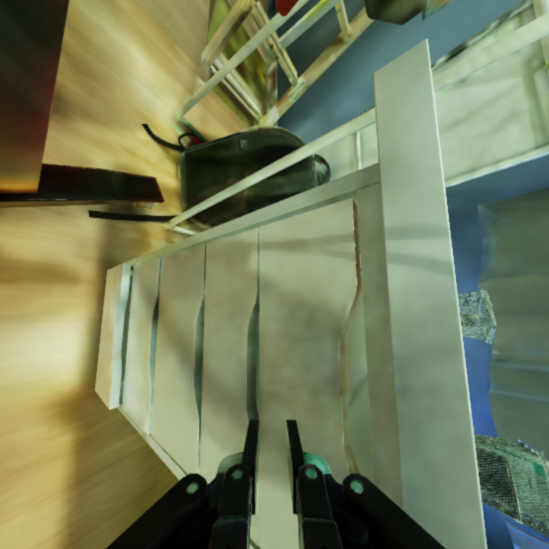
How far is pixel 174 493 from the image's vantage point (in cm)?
7.2

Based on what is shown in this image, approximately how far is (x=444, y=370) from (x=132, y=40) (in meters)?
1.19

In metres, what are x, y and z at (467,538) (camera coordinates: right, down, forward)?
(0.091, 0.127, 0.087)

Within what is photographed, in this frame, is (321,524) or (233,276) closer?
(321,524)

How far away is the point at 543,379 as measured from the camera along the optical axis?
0.48 metres

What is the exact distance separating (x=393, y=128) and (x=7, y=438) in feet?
2.74

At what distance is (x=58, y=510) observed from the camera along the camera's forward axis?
1.359 feet

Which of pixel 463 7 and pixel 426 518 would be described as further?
pixel 463 7

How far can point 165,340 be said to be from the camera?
313 millimetres

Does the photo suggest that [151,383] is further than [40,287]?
No

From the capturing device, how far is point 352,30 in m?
0.92

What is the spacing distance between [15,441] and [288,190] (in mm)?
968

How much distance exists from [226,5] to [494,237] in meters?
1.72

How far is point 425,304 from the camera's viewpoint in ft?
0.36

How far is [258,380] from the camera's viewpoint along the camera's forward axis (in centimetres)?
31.7

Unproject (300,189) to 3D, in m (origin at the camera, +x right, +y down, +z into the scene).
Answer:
(0.093, -0.314, 0.712)

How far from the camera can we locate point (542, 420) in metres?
0.49

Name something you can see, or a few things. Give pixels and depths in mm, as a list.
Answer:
- mesh basket (481,293): 428 mm
